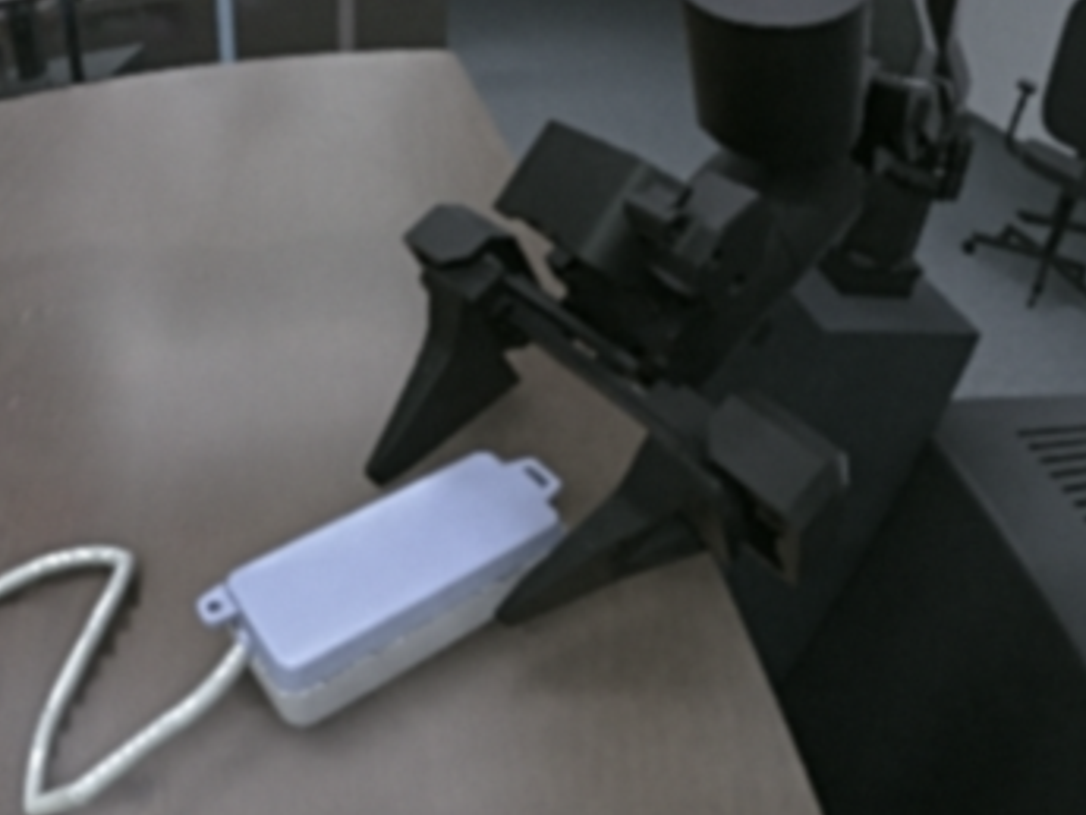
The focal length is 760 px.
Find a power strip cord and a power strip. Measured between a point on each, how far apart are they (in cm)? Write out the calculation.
Power strip cord: pixel (45, 741), depth: about 20.2 cm
Power strip: pixel (338, 615), depth: about 21.7 cm
Gap in the image plane: about 10.7 cm
Depth gap = 21.7 - 20.2 = 1.5 cm
Total distance = sqrt(gap in the image plane^2 + depth gap^2) = sqrt(10.7^2 + 1.5^2) = 10.8 cm
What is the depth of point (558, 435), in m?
0.332
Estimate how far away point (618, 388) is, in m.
0.248
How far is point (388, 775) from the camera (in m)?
0.214
